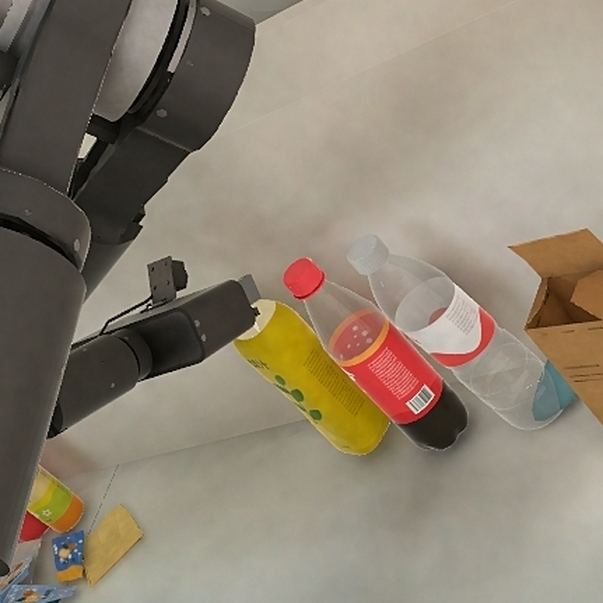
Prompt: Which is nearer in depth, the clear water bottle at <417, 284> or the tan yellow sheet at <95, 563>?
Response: the clear water bottle

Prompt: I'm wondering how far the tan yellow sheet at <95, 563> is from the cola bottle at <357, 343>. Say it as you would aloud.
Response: four hundred eighty-four millimetres

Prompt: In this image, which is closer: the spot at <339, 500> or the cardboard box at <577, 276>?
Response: the cardboard box at <577, 276>

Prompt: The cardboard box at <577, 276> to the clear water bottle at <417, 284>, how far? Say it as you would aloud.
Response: one hundred thirty-one millimetres

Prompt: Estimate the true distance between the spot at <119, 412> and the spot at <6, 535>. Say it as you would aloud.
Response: eight hundred ninety-seven millimetres

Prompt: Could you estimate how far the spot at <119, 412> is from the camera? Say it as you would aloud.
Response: one thousand three hundred fifty-three millimetres

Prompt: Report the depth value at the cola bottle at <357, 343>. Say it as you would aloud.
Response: one thousand eighteen millimetres

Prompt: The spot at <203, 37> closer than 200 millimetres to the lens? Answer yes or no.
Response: no

